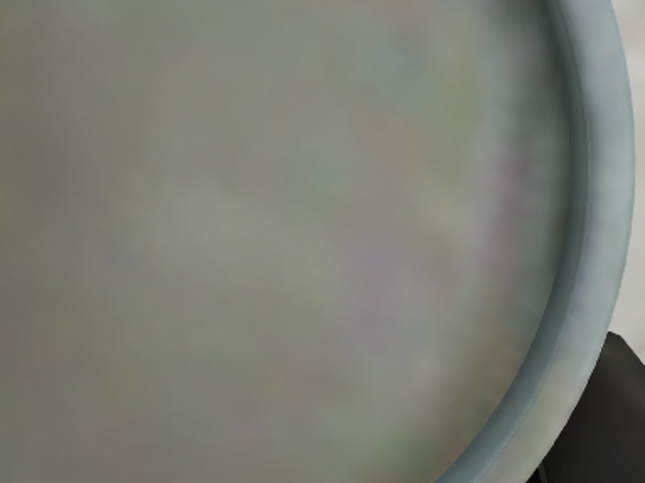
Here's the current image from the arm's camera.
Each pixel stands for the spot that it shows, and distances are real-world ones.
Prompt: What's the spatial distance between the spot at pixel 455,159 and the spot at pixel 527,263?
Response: 8 mm.

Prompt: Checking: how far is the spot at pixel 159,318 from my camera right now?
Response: 73 mm.

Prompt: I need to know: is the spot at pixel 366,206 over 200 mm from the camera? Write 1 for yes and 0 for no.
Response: 0

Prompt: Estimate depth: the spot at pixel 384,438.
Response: 75 mm.

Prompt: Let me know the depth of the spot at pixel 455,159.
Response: 70 mm.

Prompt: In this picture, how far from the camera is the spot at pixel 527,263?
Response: 72 mm.

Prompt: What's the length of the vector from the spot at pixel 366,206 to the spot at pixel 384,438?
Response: 15 mm.

